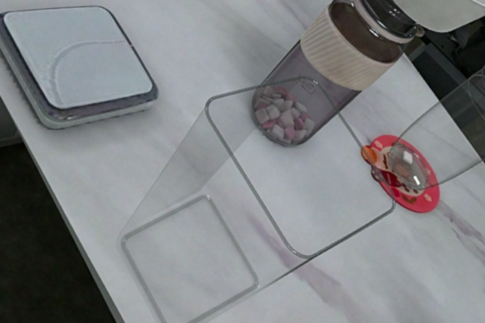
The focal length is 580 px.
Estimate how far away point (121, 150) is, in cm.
51.7
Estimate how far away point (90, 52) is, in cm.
51.9
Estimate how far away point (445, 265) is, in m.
0.67
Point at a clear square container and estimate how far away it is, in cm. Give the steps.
Position in the image: (263, 159)
Edges: (124, 261), (349, 126)
Size in the image = sqrt((349 - 124)^2 + (261 - 126)^2) = 262 px
Physical size ≈ 20.2 cm
Distance = focal length * physical size / size in the image = 580 * 20.2 / 262 = 44.7 cm
